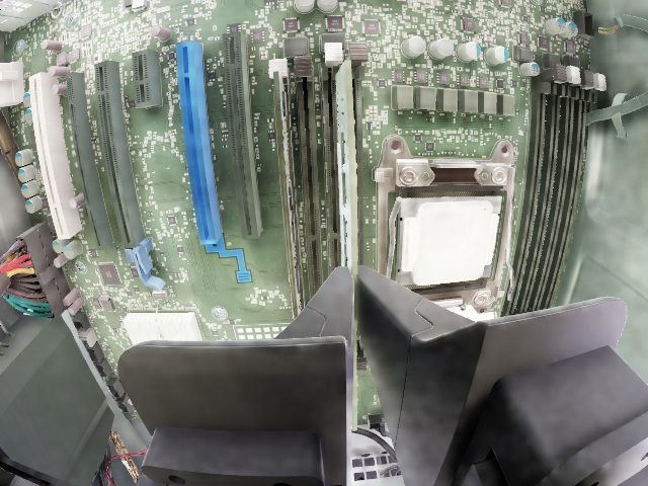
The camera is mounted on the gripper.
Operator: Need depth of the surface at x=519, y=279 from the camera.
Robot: Around 17.0 cm
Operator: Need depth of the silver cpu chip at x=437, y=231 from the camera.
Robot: Around 14.8 cm
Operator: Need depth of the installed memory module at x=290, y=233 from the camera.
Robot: Around 12.1 cm
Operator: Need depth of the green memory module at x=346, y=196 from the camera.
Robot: Around 9.7 cm
